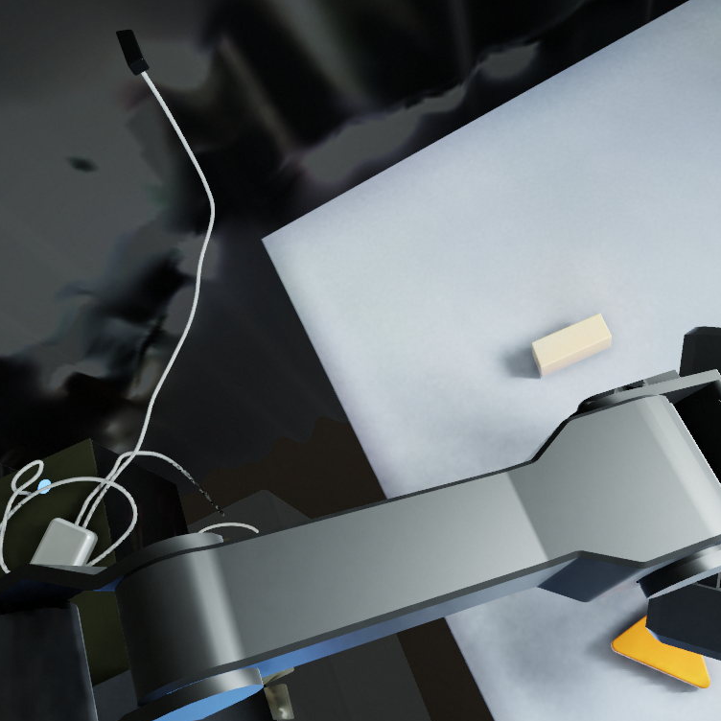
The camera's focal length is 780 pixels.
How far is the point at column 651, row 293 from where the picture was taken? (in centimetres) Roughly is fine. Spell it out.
sixty-two centimetres
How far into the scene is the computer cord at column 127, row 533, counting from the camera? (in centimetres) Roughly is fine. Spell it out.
seventy-two centimetres
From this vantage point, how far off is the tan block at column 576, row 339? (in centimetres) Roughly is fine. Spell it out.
sixty centimetres
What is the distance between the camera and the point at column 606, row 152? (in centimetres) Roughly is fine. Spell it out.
sixty-eight centimetres
